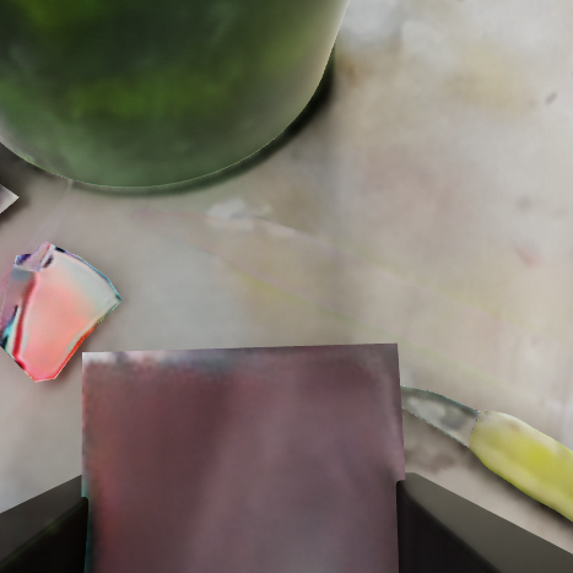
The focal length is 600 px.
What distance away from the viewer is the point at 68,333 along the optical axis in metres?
0.148

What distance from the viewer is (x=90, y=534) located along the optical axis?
0.077 m

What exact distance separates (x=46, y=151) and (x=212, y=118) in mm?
45

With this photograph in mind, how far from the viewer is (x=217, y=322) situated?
0.155m

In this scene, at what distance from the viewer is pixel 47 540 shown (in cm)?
6.6

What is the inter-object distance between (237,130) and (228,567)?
106mm

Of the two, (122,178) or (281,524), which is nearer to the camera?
(281,524)

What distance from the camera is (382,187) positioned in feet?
0.570

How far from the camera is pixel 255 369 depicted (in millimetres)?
86

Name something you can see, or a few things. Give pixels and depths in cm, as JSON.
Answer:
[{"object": "mauve brown square", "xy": [225, 550], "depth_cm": 8.0}, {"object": "pink scrap", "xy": [43, 281], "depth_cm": 15.3}]

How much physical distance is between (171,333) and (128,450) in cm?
7.5

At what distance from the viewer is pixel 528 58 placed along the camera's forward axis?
0.641 ft

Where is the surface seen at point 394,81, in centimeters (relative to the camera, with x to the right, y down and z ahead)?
(3.4, -6.4, 18.9)

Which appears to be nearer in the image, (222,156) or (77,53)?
(77,53)

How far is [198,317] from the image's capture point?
155mm

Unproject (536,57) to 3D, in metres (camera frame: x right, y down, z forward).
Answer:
(0.080, -0.074, 0.196)

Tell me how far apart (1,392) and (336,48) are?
0.143 meters

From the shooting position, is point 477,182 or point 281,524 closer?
point 281,524
